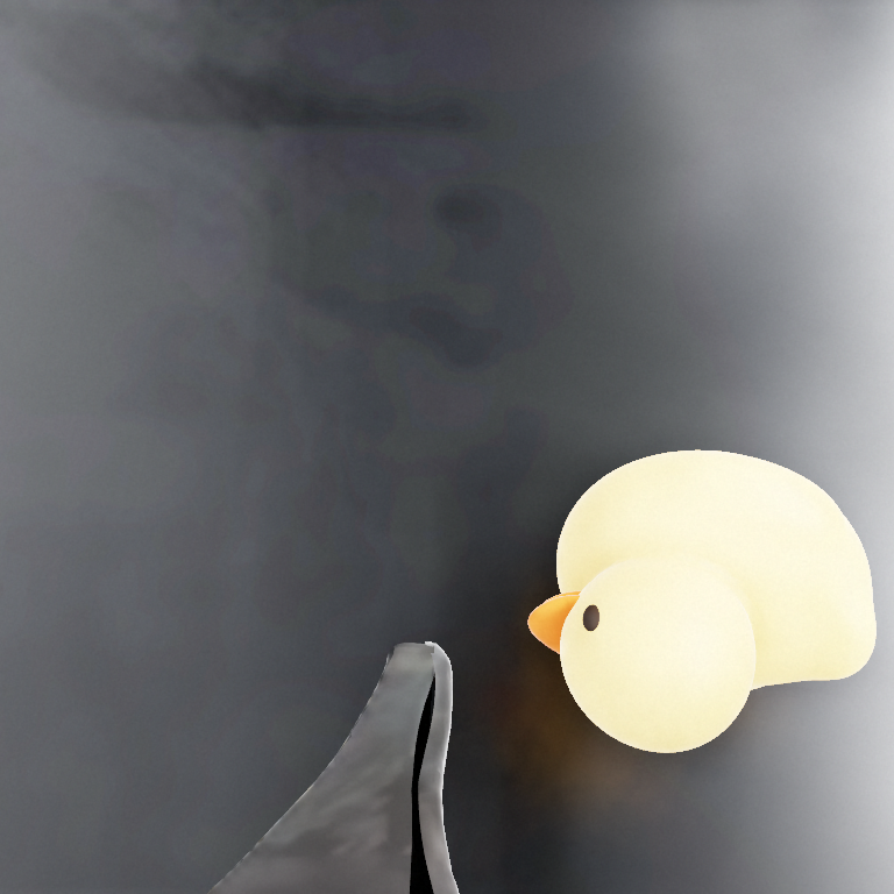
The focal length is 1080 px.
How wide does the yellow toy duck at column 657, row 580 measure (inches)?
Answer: 1.9 inches
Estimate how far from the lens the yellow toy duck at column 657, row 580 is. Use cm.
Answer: 15.5 centimeters
